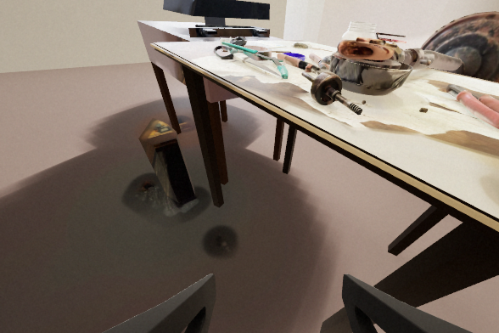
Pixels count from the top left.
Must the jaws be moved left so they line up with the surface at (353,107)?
no
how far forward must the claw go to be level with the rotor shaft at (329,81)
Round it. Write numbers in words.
nine inches
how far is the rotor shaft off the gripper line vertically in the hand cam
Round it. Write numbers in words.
up seven inches
